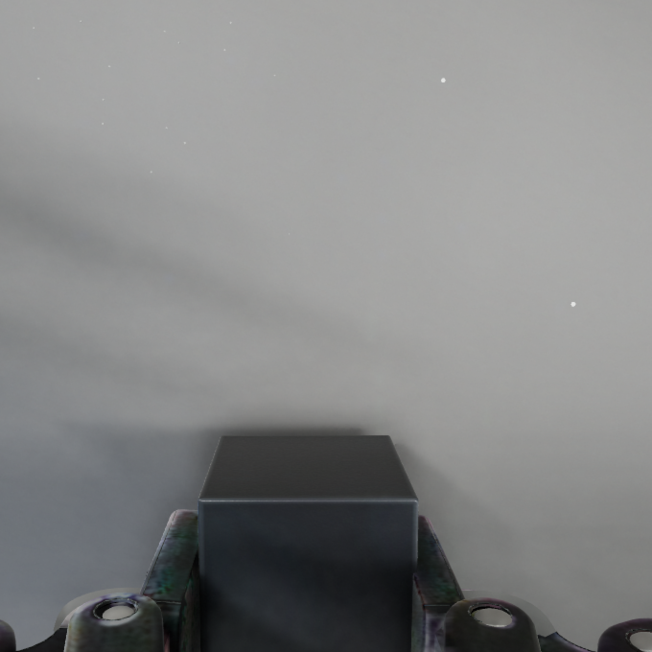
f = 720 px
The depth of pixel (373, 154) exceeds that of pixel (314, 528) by 3.5 cm.
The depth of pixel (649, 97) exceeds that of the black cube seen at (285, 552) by 3.6 cm.
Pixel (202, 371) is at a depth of 15.3 cm.
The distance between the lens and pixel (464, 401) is 15.6 cm.
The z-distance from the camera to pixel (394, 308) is 15.3 cm.
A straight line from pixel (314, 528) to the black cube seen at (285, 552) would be 0.6 cm long.
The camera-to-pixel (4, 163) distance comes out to 14.6 cm.
